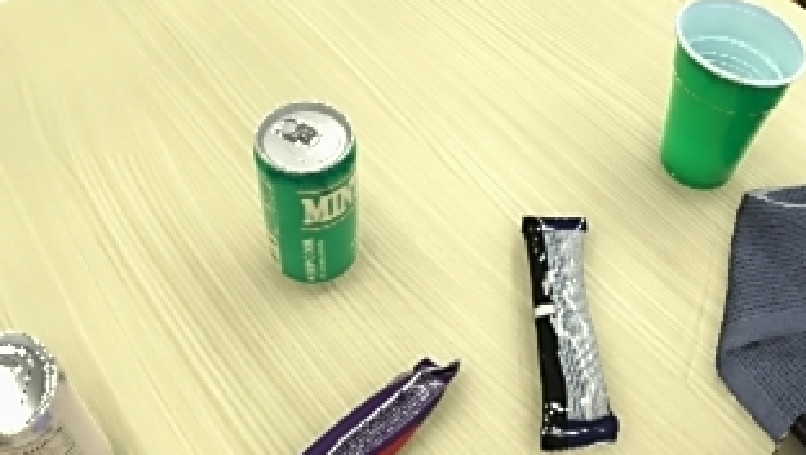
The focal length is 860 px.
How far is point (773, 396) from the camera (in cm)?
47.2
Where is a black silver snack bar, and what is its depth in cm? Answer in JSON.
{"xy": [577, 378], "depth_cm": 45.5}
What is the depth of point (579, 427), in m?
0.445
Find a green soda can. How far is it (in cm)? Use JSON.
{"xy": [295, 195], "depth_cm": 44.7}
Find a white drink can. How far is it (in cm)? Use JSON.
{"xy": [47, 412], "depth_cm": 33.4}
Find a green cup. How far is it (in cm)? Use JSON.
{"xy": [737, 96], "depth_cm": 50.7}
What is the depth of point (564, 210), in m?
0.569
